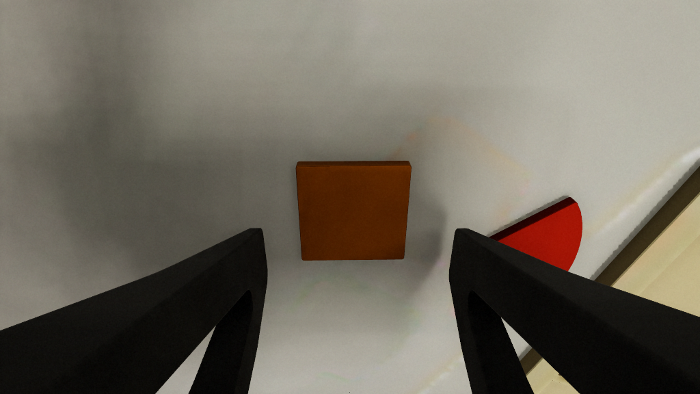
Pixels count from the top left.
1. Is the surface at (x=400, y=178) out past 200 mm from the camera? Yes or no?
No.
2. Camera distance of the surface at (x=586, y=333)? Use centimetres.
It's 4.2 cm away.
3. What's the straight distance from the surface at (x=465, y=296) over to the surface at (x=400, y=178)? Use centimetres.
About 2.9 cm apart.
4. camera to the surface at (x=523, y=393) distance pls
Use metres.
0.069 m from the camera.
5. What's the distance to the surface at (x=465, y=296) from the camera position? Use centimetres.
Somewhere near 8.1 cm.
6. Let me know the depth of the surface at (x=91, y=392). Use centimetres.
3.3 cm from the camera.
